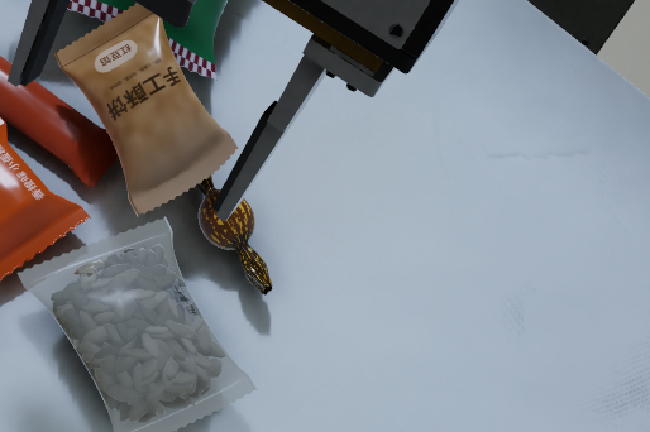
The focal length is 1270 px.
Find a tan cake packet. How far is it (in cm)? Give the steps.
Pixel: (173, 129)
Endpoints: (97, 29), (191, 187)
Size in the image = √((191 − 97)² + (187 − 29)²) = 184 px
Physical size ≈ 8.4 cm
Depth = focal length × physical size / size in the image = 1270 × 8.4 / 184 = 58.0 cm
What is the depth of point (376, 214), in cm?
59.3
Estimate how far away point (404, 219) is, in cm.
59.4
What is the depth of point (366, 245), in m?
0.586
